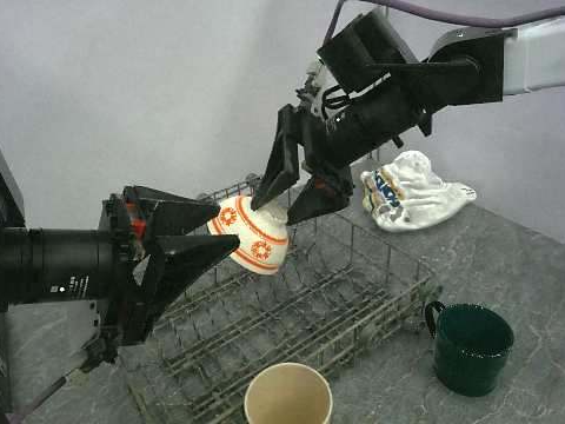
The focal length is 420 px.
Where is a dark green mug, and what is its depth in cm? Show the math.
Pixel: (465, 336)
Edge pixels: (462, 395), (471, 303)
Size in the image = √((471 - 462)² + (395 - 303)²) = 92 px
Actual size ≈ 11.7 cm
Distance = focal length · actual size / size in the image = 420 · 11.7 / 92 = 53.4 cm
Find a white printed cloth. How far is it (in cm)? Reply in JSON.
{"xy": [393, 204], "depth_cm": 86.8}
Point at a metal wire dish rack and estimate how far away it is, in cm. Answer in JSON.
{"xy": [427, 286], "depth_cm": 58.9}
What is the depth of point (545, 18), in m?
0.346
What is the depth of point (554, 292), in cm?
68.8
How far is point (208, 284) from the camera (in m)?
0.766
